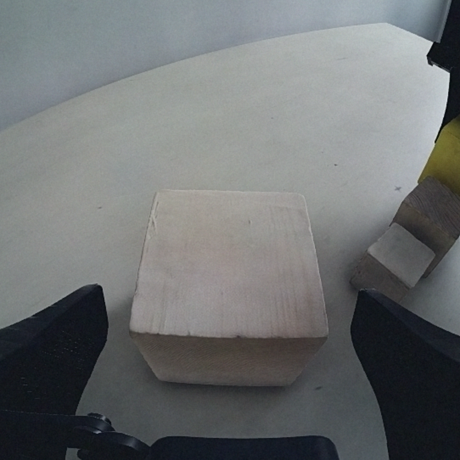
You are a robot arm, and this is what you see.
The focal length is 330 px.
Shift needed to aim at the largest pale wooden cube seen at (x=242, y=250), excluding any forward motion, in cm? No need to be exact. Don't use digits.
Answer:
zero centimetres to the right, one centimetre up
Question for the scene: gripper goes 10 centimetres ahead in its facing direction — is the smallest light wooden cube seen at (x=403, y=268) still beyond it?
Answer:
no
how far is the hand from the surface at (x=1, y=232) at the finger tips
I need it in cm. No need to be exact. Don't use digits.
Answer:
twenty-four centimetres
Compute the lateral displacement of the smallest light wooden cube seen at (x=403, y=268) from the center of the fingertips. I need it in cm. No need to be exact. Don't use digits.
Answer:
eleven centimetres to the right
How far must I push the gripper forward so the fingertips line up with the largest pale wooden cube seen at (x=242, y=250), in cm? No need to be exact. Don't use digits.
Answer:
three centimetres
